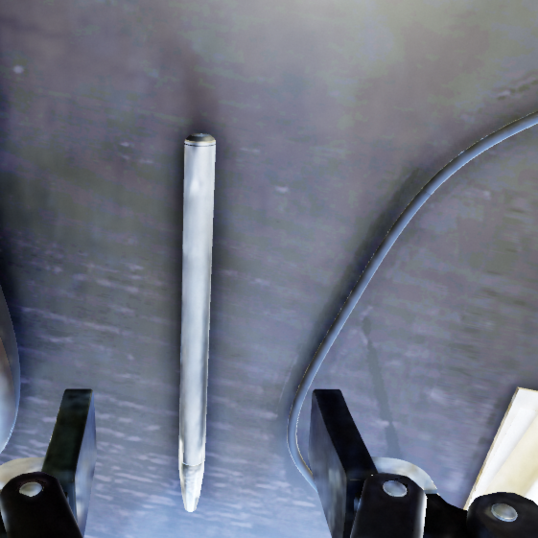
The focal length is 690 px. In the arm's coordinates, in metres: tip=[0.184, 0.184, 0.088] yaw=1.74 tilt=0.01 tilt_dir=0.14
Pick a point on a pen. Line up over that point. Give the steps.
Pen: at (194, 438)
Spot straight below the gripper: (195, 341)
Offset right in the image ≈ 0.000 m
Offset up in the image ≈ -0.037 m
Image right, in the arm's axes = (cos(yaw), sin(yaw)) = (cos(1.74), sin(1.74)) = (-0.168, 0.986)
Image up, in the arm's axes = (-sin(yaw), cos(yaw)) = (-0.986, -0.168)
Move = offset right × image right + offset up × image up = 0.000 × (-0.168, 0.986) + (-0.037) × (-0.986, -0.168) = (0.036, 0.006) m
Goal = tip + move = (0.184, 0.184) + (0.036, 0.006) = (0.220, 0.190) m
Distance to move = √(0.036² + 0.006²) = 0.036 m
Lined up before moving (within 0.02 m)? 0.036 ≥ 0.02, so no
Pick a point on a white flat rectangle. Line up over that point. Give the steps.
White flat rectangle: at (517, 418)
Spot straight below the gripper: (195, 341)
Offset right in the image ≈ 0.113 m
Offset up in the image ≈ -0.034 m
Image right, in the arm's axes = (cos(yaw), sin(yaw)) = (cos(1.74), sin(1.74)) = (-0.168, 0.986)
Image up, in the arm's axes = (-sin(yaw), cos(yaw)) = (-0.986, -0.168)
Move = offset right × image right + offset up × image up = 0.113 × (-0.168, 0.986) + (-0.034) × (-0.986, -0.168) = (0.015, 0.117) m
Goal = tip + move = (0.184, 0.184) + (0.015, 0.117) = (0.199, 0.301) m
Distance to move = √(0.015² + 0.117²) = 0.118 m
Lined up before moving (within 0.02 m)? 0.118 ≥ 0.02, so no
